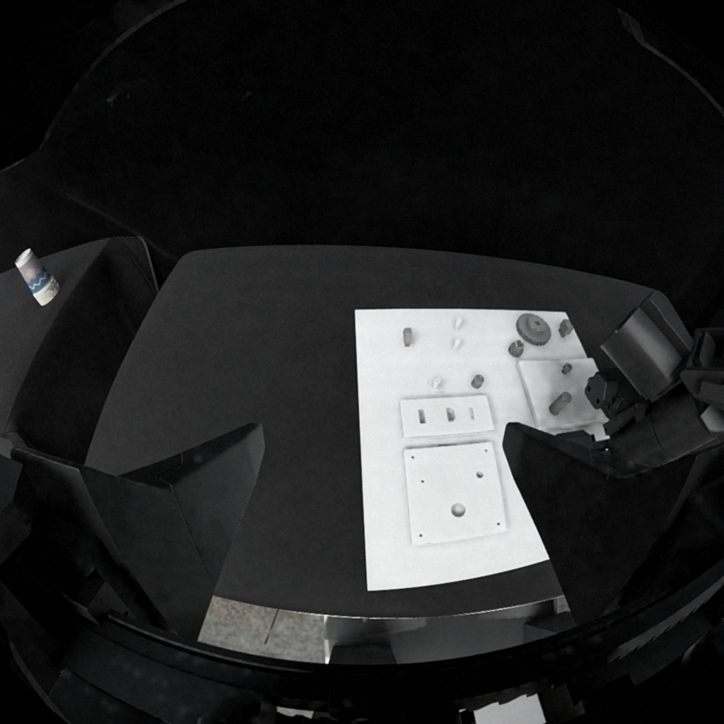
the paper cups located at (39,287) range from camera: 20 inches.
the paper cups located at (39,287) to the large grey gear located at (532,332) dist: 43 inches.
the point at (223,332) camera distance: 19 inches.
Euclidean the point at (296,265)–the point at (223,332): 7 inches.
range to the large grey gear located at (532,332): 18 inches.
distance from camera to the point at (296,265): 22 inches.
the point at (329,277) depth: 21 inches.
